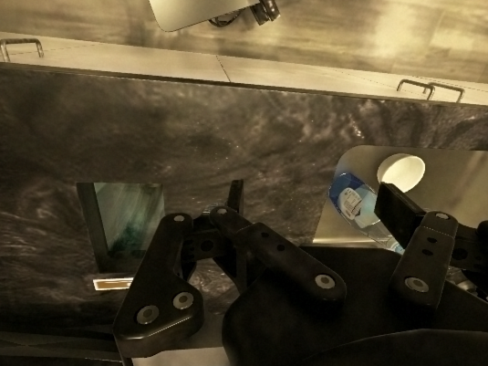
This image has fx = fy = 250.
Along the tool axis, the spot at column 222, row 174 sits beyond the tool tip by 27cm.
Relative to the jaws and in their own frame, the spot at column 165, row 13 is 20cm left, 16cm up and 33cm forward.
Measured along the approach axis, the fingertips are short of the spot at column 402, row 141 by 33cm.
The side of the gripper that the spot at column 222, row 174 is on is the left.
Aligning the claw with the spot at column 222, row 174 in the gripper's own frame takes 10cm left and 10cm down.
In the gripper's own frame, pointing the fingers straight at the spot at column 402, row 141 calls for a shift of 25cm right and 5cm down.
